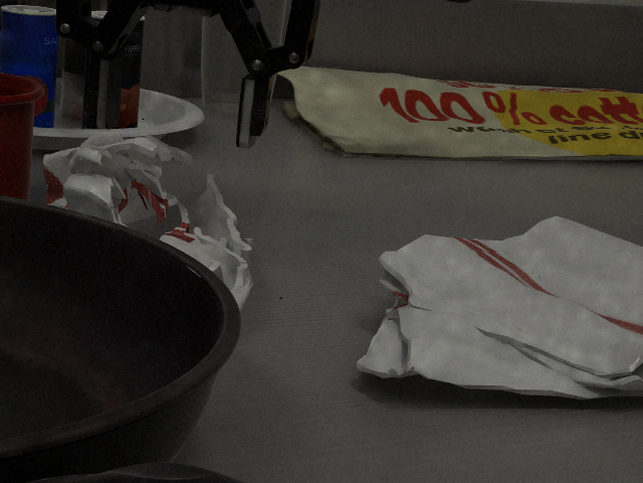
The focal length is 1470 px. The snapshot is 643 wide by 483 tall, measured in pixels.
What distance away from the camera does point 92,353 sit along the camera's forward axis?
61.1 cm

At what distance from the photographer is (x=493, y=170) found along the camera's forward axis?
1.106 meters

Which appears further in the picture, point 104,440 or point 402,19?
point 402,19

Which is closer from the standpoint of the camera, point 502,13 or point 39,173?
point 39,173

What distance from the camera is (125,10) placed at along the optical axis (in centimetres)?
74.7

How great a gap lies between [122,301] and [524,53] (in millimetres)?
884

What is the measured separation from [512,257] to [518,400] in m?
0.149

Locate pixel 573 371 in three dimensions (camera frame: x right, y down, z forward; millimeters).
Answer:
(109, 56, 636)

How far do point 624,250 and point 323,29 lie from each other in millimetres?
578

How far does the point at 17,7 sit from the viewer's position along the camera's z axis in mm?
1037

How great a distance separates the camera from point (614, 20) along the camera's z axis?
146.9 centimetres

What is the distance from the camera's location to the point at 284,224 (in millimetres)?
889

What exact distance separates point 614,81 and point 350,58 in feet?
1.011

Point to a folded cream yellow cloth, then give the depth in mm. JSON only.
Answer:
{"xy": [393, 120], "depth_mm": 1200}

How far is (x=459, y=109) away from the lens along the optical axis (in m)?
1.262

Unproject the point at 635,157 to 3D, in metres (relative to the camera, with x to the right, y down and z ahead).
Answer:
(0.253, -0.068, 1.187)

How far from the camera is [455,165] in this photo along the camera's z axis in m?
1.110

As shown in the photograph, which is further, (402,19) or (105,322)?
(402,19)
